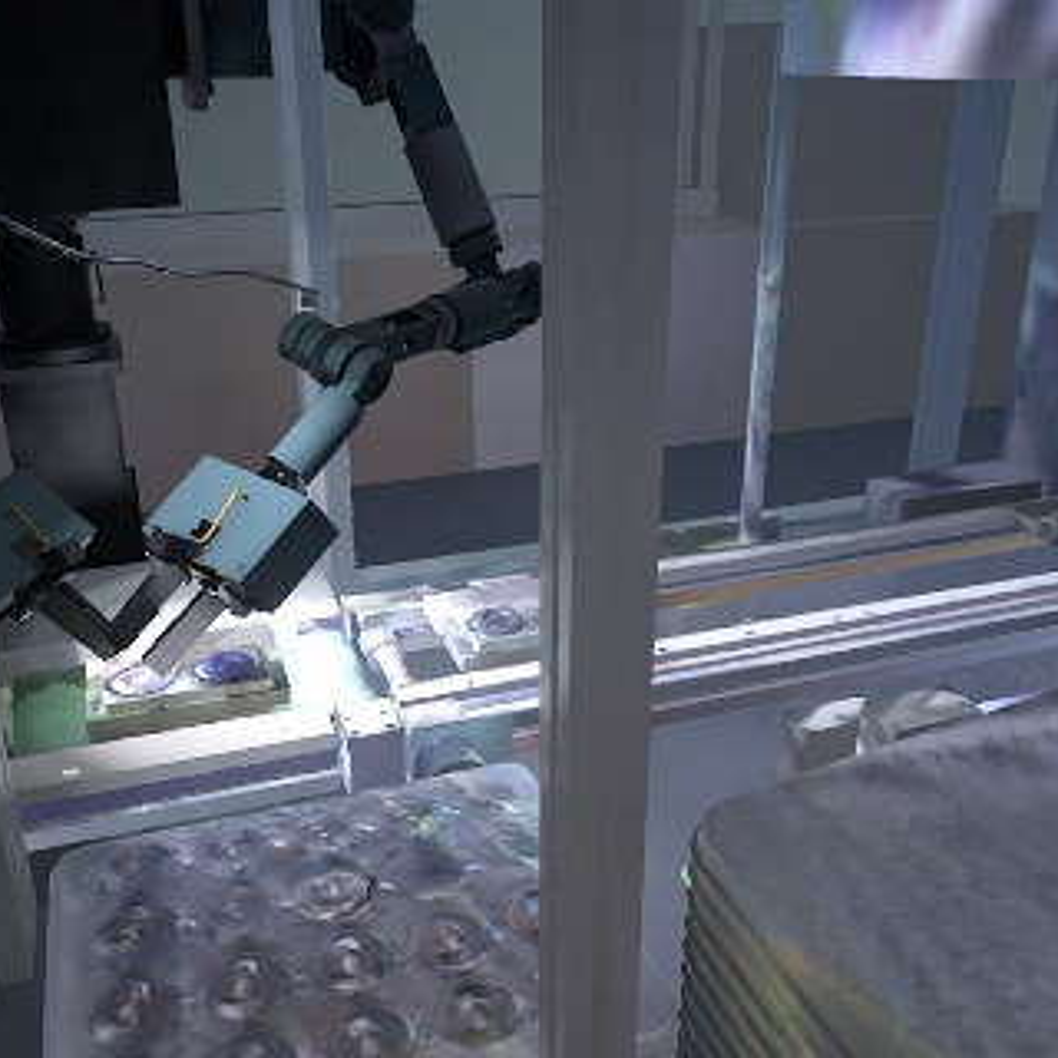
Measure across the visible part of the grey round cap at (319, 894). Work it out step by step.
Actual size ≈ 4.5 cm
Edges: (294, 894), (366, 894)
Size in the image = 366 − 294 = 72 px
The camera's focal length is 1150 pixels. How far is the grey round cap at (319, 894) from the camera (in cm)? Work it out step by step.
Distance from the camera = focal length × actual size / size in the image = 1150 × 4.5 / 72 = 71.9 cm
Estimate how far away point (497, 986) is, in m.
0.64
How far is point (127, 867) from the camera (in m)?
0.74
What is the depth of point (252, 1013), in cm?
62.8
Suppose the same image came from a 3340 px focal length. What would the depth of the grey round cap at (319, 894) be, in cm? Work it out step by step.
Distance from the camera = focal length × actual size / size in the image = 3340 × 4.5 / 72 = 208.8 cm
